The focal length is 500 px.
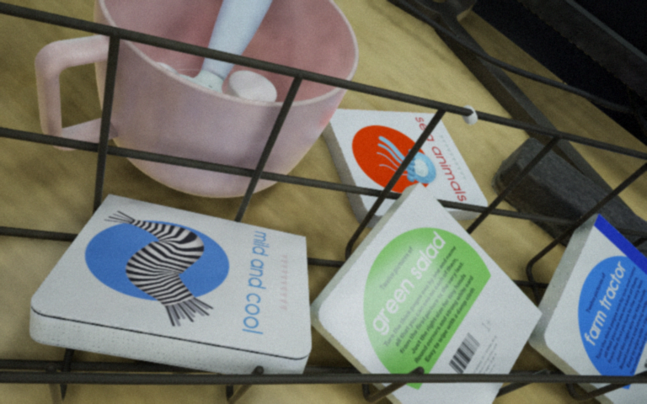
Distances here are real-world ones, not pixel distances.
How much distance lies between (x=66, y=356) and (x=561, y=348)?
244 millimetres

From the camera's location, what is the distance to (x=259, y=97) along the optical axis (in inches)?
11.41

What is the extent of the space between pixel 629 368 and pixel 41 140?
1.065ft

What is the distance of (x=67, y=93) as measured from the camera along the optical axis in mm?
287

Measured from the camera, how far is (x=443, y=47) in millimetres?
484

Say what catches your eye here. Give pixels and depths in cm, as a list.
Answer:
- black wire rack [24,13]: 16.2 cm
- white board book [259,295]: 20.9 cm

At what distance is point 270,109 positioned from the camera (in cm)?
21.2

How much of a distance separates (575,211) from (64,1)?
0.37 meters

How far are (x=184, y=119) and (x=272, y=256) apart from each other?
0.242 ft

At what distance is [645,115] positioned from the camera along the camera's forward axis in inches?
36.31

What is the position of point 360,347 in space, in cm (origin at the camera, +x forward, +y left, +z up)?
(22.8, -1.7, -6.5)

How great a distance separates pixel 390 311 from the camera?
0.24 m

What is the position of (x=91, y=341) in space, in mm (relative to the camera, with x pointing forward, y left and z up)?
(175, 80, -48)

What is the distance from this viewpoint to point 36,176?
25.1 centimetres

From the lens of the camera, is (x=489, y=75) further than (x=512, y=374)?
Yes

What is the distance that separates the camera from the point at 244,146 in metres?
0.23

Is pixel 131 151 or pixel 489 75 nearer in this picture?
pixel 131 151

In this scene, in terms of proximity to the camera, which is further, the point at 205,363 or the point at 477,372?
the point at 477,372
